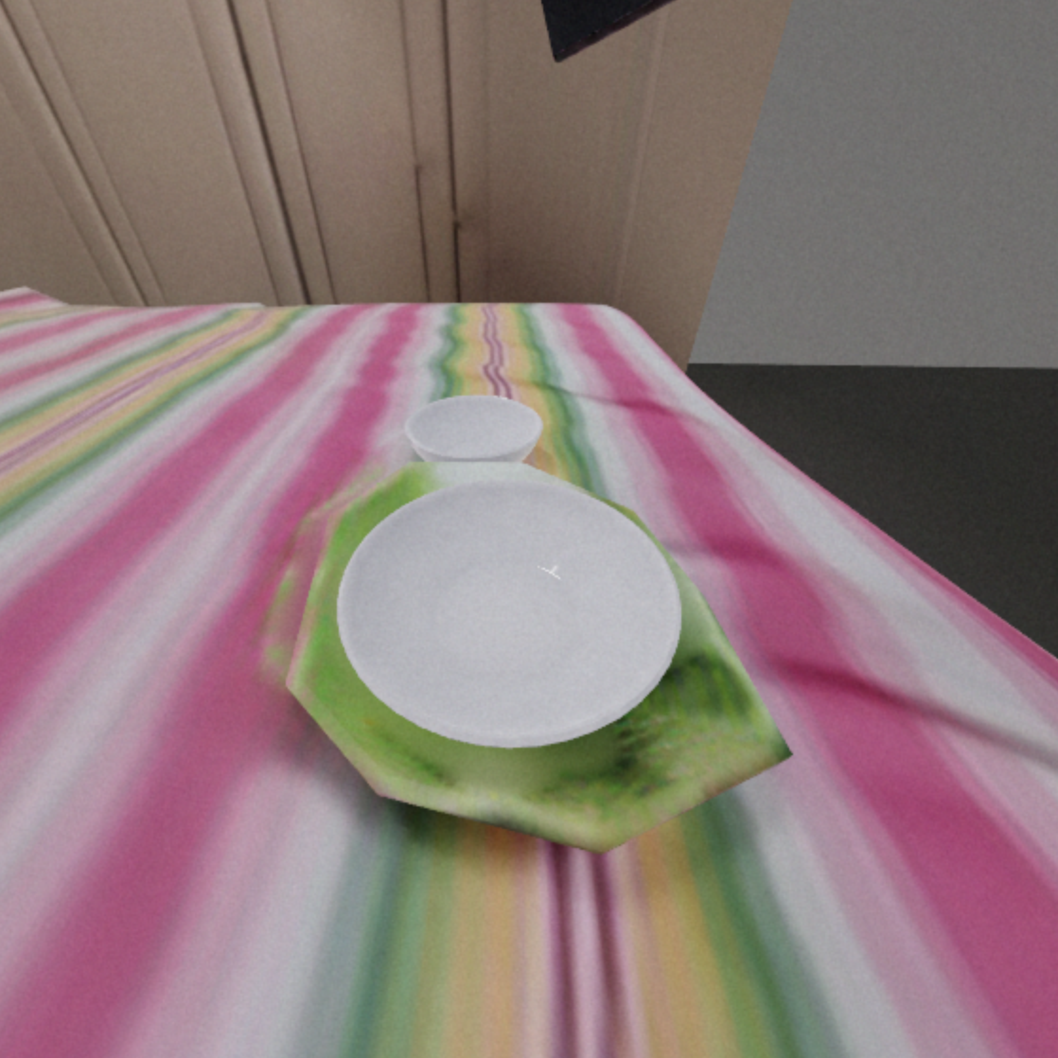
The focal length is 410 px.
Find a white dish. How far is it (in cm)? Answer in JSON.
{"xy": [472, 415], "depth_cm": 19.1}
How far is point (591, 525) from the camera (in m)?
0.12
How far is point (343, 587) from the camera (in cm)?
9.3
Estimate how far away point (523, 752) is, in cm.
8.1
